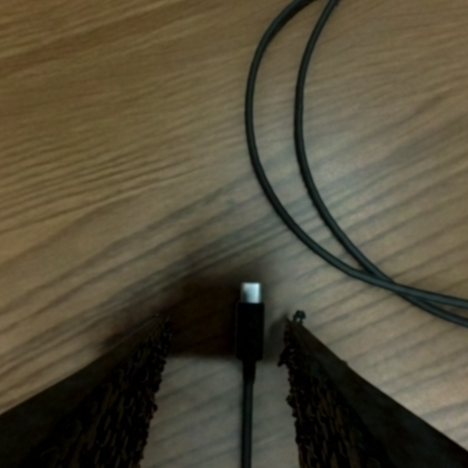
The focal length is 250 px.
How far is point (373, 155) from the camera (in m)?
0.116
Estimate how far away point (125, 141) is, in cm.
11.8
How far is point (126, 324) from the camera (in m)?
0.107
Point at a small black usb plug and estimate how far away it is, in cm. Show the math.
Location: (249, 317)
Endpoints: (248, 384), (250, 282)
Size in pixels = √((250 - 248)² + (384 - 282)²) = 102 px
True size ≈ 3.9 cm
Distance = focal length × true size / size in pixels = 250 × 3.9 / 102 = 9.6 cm
